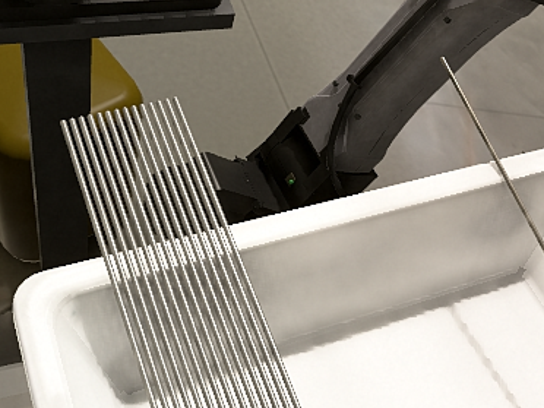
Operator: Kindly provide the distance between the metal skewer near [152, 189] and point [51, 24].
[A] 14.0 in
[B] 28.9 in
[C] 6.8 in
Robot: C
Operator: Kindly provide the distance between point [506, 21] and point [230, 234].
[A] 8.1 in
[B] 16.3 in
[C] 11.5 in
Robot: C
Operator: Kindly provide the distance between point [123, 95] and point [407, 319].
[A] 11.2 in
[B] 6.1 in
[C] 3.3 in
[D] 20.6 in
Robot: D
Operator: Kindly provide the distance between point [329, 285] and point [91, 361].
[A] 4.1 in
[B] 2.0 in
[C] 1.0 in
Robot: A
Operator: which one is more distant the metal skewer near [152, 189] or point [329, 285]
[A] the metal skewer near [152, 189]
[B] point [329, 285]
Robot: B
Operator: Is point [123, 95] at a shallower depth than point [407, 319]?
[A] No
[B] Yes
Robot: A
